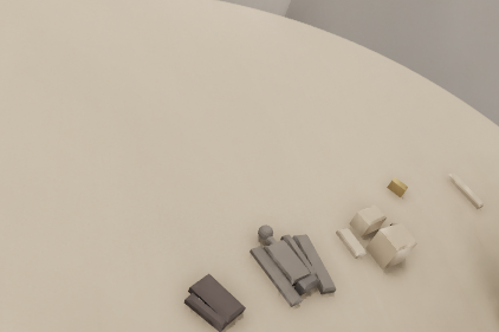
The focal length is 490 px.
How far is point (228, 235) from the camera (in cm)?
23.1
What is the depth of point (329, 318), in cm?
21.5
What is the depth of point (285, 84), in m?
0.352
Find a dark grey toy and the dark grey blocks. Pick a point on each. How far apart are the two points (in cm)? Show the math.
Dark grey toy: at (286, 264), depth ≈ 22.2 cm
Dark grey blocks: at (216, 314), depth ≈ 19.4 cm
Gap in the image plane ≈ 3.7 cm
Depth gap = 22.2 - 19.4 = 2.8 cm
Total distance = √(gap in the image plane² + depth gap²) = √(3.7² + 2.8²) = 4.6 cm
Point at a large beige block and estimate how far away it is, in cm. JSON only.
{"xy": [389, 239], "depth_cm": 23.9}
